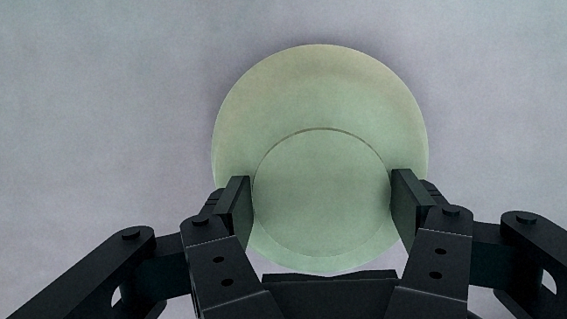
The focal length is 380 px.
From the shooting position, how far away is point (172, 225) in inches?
9.66

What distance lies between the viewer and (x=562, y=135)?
0.210 m

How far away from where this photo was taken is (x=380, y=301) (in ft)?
0.251

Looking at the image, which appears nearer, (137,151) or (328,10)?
(328,10)

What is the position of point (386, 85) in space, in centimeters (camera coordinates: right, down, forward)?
(4.6, -3.3, 16.5)

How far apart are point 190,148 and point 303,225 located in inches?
3.94

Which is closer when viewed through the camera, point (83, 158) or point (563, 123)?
point (563, 123)

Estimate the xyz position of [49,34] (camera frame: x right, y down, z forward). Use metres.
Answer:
(-0.127, -0.068, 0.212)

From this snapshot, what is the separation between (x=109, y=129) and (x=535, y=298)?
219 millimetres

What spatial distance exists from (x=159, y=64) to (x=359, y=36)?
0.111 m

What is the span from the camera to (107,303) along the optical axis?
9.1 centimetres

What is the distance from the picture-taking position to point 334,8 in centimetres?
19.8

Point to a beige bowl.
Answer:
(307, 187)

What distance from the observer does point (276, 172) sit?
0.152m

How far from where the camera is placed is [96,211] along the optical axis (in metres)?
0.245

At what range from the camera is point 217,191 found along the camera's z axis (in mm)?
148

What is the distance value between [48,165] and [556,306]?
0.842 ft

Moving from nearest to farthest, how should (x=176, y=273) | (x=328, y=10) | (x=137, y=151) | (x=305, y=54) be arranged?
1. (x=176, y=273)
2. (x=305, y=54)
3. (x=328, y=10)
4. (x=137, y=151)
